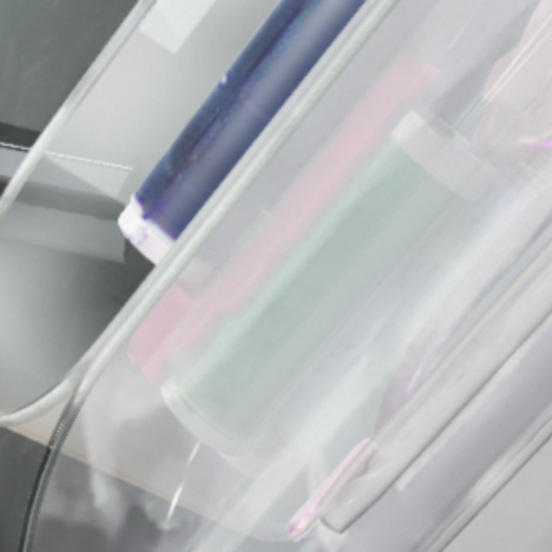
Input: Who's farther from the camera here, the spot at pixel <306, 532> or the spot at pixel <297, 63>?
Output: the spot at pixel <297, 63>
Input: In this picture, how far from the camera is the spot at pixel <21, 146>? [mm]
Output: 265 millimetres
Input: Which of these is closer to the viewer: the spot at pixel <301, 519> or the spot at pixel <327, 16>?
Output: the spot at pixel <301, 519>
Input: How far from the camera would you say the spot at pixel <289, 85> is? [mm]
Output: 184 millimetres
